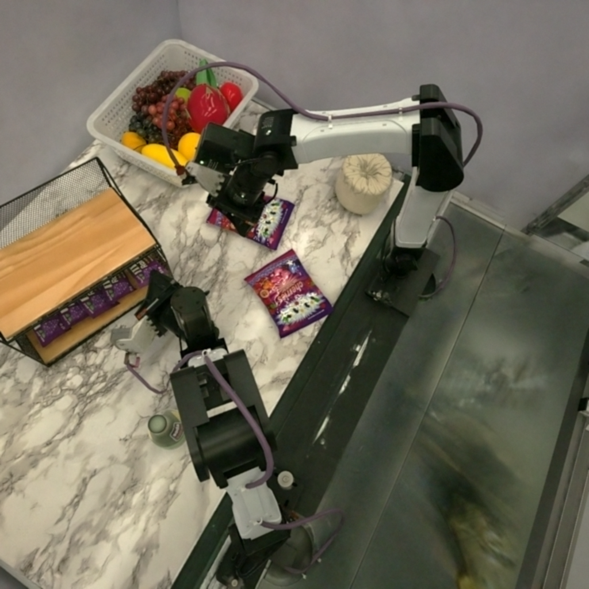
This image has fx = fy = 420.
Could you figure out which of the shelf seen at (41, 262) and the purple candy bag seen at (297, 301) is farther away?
The purple candy bag.

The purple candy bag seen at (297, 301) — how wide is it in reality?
0.122 m.

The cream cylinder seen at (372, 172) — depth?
0.972 m.

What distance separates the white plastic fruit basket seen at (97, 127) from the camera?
0.935 m.

